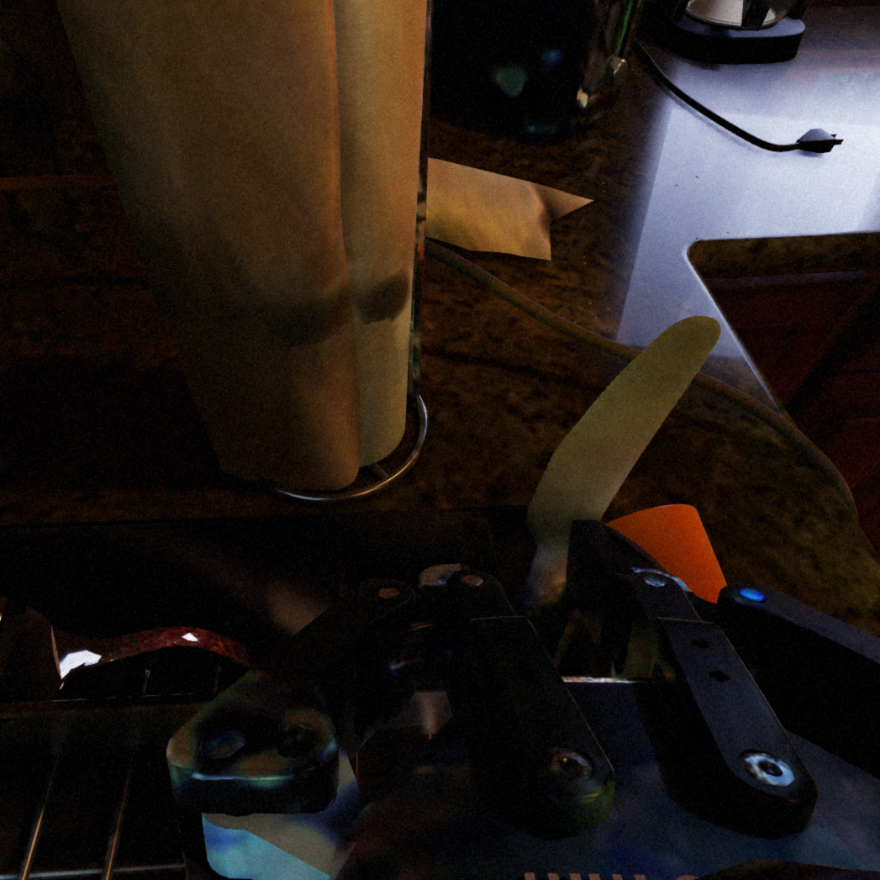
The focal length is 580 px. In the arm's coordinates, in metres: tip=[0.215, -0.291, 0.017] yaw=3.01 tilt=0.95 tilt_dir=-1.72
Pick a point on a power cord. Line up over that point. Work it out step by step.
Power cord: pixel (468, 266)
Where the gripper would land: (484, 663)
Gap right in the image ≈ 0.000 m
Gap up in the image ≈ 0.265 m
Image right, in the arm's axes = (cos(yaw), sin(yaw)) = (cos(3.01), sin(3.01)) = (-0.991, 0.131)
Image up, in the arm's axes = (-sin(yaw), cos(yaw)) = (-0.131, -0.991)
Move = gap right · image right + gap up · image up = 0.000 · (-0.991, 0.131) + 0.265 · (-0.131, -0.991) = (-0.035, -0.263) m
Goal = tip + move = (0.215, -0.291) + (-0.035, -0.263) = (0.180, -0.554) m
Distance to move = √((-0.035)² + (-0.263)²) = 0.265 m
Lined up before the move (within 0.02 m)? 0.265 ≥ 0.02, so no
